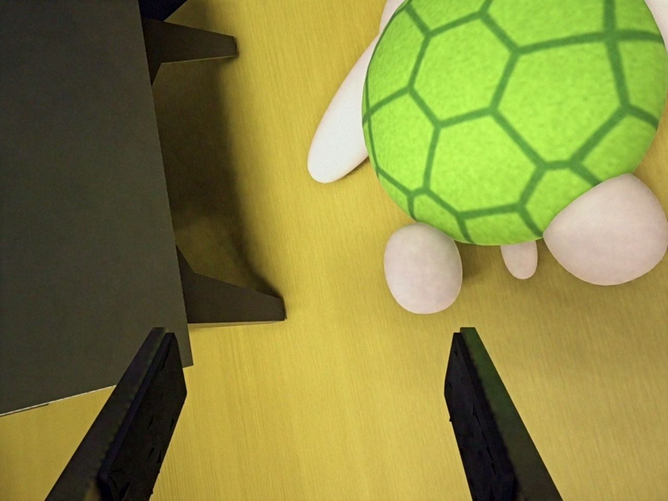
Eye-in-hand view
pixel (156, 260) camera distance: 0.31 m
true distance pixel (156, 260) to pixel (564, 401): 0.27 m
camera range to pixel (391, 320): 0.36 m
